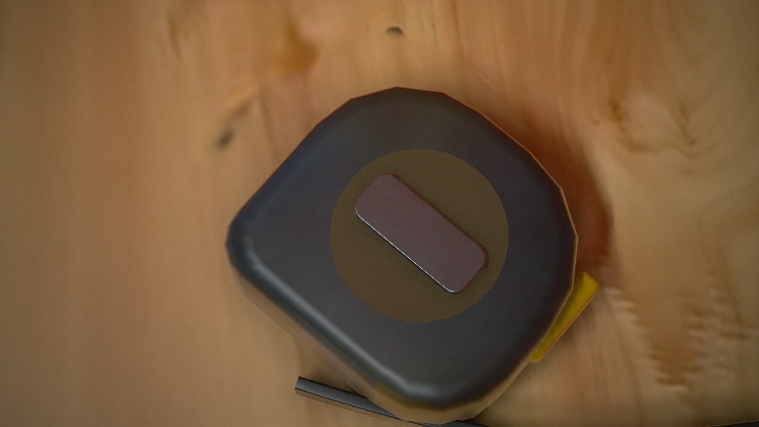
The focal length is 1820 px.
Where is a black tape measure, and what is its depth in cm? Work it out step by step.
Position in the image: (393, 295)
Endpoints: (303, 396), (512, 138)
Size in pixels = sqrt((512 - 303)**2 + (396 - 138)**2) = 332 px
Actual size ~ 7.3 cm
Distance = focal length * actual size / size in pixels = 1820 * 7.3 / 332 = 40.0 cm
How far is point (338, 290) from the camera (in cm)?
38.4
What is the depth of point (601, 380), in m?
0.413
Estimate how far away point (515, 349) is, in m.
0.382
